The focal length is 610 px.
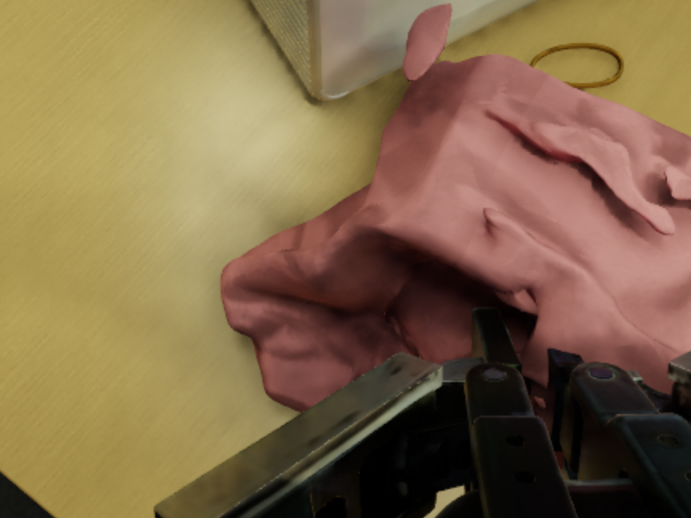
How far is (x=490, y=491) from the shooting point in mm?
83

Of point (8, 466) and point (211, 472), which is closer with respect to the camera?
point (211, 472)

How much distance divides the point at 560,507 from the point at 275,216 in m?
0.210

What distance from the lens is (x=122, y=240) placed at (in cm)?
27.0

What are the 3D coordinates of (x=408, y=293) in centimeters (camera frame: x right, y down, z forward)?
(2.2, 1.2, 20.6)

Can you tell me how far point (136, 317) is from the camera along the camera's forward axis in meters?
0.263

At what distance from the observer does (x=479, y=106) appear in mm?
177

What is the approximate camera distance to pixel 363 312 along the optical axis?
9.00 inches

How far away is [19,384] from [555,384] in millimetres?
219

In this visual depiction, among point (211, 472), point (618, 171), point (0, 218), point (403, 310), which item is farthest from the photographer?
point (0, 218)

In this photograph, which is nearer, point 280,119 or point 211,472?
point 211,472

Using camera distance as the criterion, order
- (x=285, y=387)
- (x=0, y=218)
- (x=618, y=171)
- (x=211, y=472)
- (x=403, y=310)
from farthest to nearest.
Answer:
(x=0, y=218)
(x=285, y=387)
(x=403, y=310)
(x=618, y=171)
(x=211, y=472)

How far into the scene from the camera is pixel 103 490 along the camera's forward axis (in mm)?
248

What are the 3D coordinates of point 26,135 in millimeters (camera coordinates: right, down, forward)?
(-138, -54, 280)

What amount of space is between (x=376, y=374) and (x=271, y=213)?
0.166 m

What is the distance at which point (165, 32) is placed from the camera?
0.954ft

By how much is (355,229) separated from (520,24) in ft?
0.592

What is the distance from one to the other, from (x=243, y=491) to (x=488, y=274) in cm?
8.3

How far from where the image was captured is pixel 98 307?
264mm

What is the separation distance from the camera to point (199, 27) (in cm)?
29.2

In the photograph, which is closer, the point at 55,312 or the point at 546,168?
the point at 546,168

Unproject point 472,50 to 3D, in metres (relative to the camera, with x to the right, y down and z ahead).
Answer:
(0.061, -0.100, 0.291)

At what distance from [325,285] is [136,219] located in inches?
4.62
